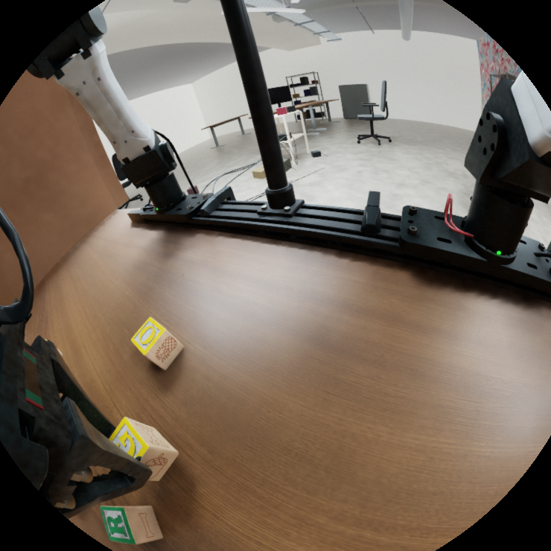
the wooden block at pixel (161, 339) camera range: 6.3 inches
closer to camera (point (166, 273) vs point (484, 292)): point (484, 292)
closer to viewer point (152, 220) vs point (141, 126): point (141, 126)
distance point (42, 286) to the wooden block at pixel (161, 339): 28.1 inches
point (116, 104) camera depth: 6.6 inches
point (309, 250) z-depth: 9.4 inches
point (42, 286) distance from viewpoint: 16.8 inches
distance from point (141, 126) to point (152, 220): 8.8 inches
